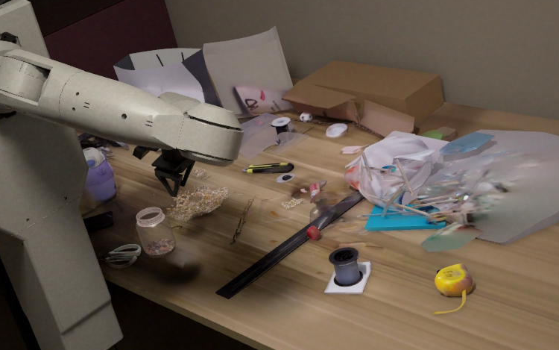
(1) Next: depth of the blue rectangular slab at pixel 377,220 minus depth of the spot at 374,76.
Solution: -0.57 m
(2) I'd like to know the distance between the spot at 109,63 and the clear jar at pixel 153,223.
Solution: 1.29 m
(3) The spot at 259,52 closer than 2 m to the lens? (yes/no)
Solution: no
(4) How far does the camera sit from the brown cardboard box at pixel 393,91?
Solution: 2.72 m
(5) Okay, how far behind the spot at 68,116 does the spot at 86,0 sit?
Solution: 1.79 m
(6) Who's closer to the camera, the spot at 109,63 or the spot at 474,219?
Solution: the spot at 474,219
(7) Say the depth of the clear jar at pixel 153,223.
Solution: 2.33 m
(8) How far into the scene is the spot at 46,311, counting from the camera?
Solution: 2.21 m
